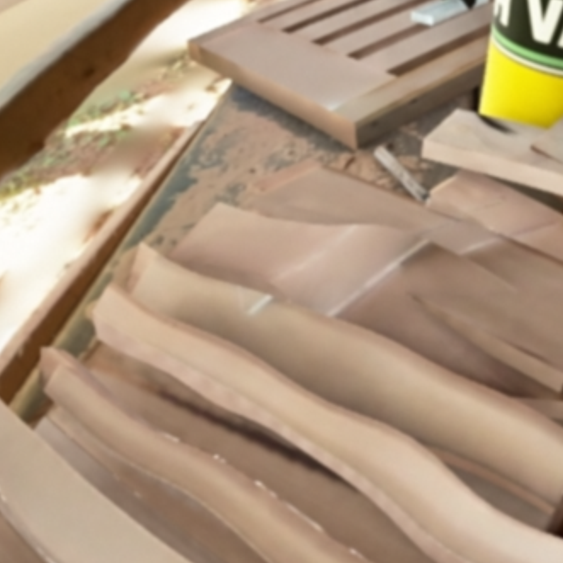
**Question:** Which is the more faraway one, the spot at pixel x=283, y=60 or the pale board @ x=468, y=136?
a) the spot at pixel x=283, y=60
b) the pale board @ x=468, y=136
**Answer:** a

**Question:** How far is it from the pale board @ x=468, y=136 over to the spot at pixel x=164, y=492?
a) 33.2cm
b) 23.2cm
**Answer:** a

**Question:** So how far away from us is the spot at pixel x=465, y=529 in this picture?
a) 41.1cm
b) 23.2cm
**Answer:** b

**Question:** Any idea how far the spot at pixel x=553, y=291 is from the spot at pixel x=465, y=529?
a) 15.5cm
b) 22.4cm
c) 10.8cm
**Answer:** a

